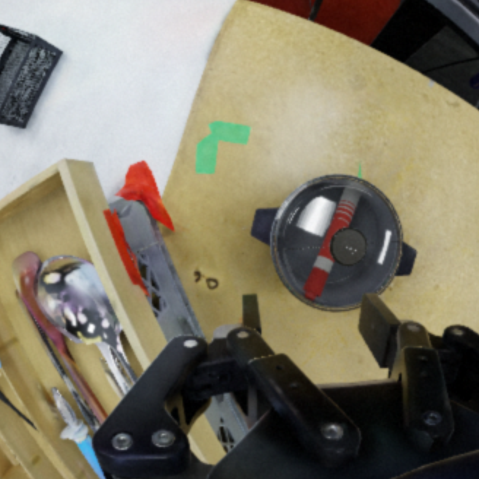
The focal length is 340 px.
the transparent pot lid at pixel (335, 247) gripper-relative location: right: 4.0 cm, then up: 0.5 cm, then forward: 10.2 cm
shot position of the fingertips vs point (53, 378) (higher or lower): higher
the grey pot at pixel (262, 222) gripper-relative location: left: 1.6 cm, then up: 1.6 cm, then forward: 14.6 cm
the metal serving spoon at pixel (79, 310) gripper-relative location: left: 16.0 cm, then down: 3.4 cm, then forward: 6.5 cm
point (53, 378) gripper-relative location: left: 21.7 cm, then down: 11.7 cm, then forward: 7.9 cm
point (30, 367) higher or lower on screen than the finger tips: lower
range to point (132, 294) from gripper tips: 13.5 cm
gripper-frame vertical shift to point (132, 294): down: 2.1 cm
